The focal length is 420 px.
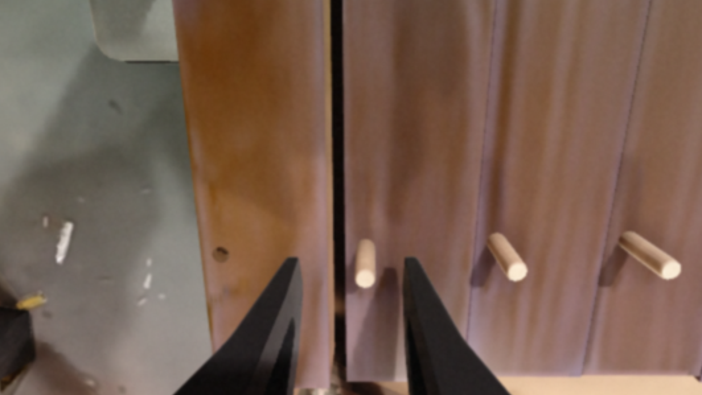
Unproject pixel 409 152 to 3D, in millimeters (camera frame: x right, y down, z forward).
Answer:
(17, -13, 120)

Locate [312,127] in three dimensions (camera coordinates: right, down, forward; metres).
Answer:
(-0.011, -0.020, 0.119)

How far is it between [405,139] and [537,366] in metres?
0.091

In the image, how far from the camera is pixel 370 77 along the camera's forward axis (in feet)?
0.372

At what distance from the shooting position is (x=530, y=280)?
0.132 m

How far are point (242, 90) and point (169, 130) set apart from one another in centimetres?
101.0

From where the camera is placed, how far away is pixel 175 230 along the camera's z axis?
43.95 inches

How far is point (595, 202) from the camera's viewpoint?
0.401 feet

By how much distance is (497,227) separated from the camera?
0.126m

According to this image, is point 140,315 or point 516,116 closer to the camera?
point 516,116

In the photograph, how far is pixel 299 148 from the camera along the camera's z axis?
121 millimetres

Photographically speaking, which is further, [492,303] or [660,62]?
[492,303]

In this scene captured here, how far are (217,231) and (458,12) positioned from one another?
93 mm

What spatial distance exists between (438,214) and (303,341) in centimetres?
6.2

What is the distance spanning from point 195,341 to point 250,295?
4.010ft

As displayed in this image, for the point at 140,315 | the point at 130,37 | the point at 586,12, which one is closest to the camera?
the point at 586,12

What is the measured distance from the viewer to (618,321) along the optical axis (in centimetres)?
13.5

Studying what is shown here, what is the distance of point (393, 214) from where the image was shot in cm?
12.6

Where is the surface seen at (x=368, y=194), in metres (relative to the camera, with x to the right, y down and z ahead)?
(0.005, -0.001, 0.124)

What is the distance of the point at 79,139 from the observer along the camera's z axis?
104.7 cm

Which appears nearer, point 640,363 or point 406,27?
point 406,27

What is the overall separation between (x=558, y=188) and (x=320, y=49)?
79 millimetres

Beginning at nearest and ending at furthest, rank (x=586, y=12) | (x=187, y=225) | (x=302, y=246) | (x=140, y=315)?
1. (x=586, y=12)
2. (x=302, y=246)
3. (x=187, y=225)
4. (x=140, y=315)
